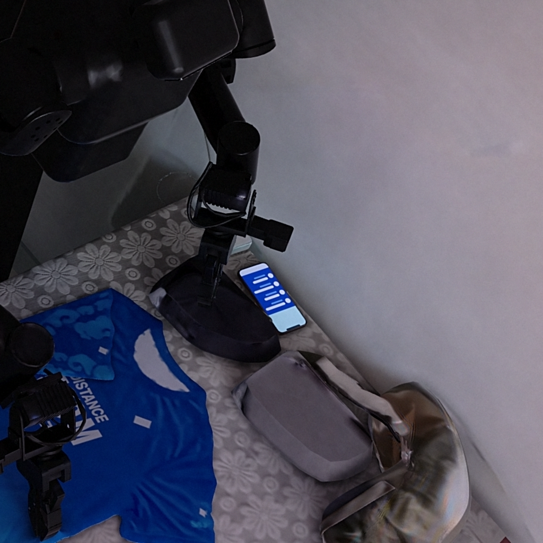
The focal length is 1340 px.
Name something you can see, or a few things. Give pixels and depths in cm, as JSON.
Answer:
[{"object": "smartphone", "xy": [251, 279], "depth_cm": 273.3}, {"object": "crumpled bag", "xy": [406, 448], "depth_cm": 249.9}]

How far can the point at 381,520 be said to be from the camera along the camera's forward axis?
241.0 centimetres

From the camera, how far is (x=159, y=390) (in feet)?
8.20

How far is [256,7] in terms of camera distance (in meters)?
2.18

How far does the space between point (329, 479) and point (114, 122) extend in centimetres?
81.7

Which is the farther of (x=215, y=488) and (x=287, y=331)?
(x=287, y=331)

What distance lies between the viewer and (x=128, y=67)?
1973 millimetres

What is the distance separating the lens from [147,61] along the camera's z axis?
193.9 centimetres

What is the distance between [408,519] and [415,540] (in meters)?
0.04

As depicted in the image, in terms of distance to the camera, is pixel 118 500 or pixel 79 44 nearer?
pixel 79 44

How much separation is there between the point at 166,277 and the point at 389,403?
49.4 centimetres

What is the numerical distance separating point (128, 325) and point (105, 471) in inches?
12.86

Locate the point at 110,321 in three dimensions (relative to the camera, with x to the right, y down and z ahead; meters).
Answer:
(-0.305, 0.095, 2.549)

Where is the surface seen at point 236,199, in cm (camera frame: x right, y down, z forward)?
(-6.2, -12.6, 234.8)

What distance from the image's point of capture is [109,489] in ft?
7.66

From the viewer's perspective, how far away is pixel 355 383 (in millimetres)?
2620

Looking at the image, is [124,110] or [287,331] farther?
[287,331]

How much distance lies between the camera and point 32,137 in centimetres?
191.8
